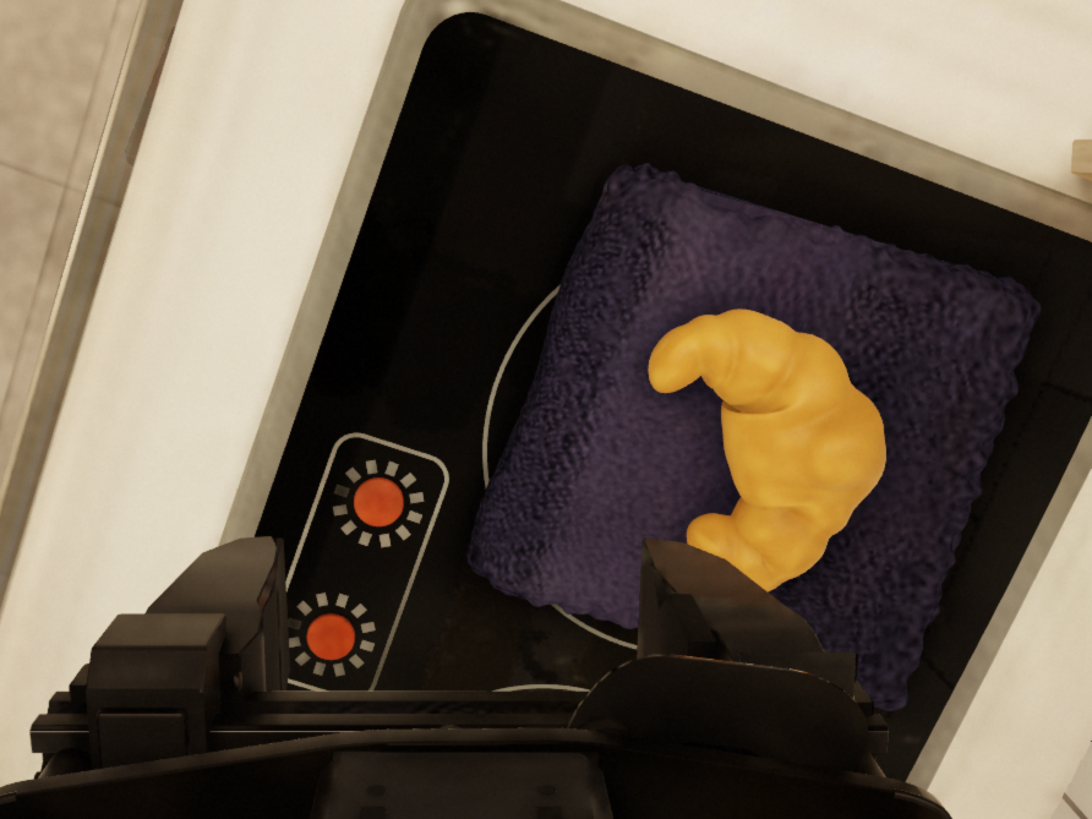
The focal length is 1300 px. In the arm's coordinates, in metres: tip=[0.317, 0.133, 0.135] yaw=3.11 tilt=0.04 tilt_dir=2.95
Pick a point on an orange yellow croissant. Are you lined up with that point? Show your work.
Orange yellow croissant: pixel (791, 481)
Going straight down, the gripper lands at: (448, 445)
Gap right in the picture ≈ 0.072 m
Gap up in the picture ≈ -0.001 m
Picture right, in the arm's axes = (cos(yaw), sin(yaw)) = (cos(3.11), sin(3.11)) = (-1.000, 0.032)
Picture up, in the arm's axes = (-sin(yaw), cos(yaw)) = (-0.032, -1.000)
Move = gap right * picture right + gap up * picture up = 0.072 * (-1.000, 0.032) + (-0.001) * (-0.032, -1.000) = (-0.072, 0.003) m
Goal = tip + move = (0.317, 0.133) + (-0.072, 0.003) = (0.245, 0.136) m
Distance to move = sqrt((-0.072)^2 + 0.003^2) = 0.072 m
Lined up (within 0.02 m)? 0.072 >= 0.02, so no
